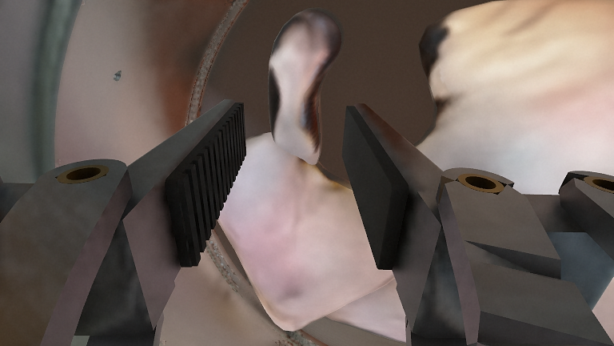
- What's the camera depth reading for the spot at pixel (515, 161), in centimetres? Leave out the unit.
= 12.2
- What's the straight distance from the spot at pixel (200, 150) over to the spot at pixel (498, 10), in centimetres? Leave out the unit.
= 11.8
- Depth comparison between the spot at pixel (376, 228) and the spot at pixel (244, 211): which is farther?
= spot at pixel (244, 211)
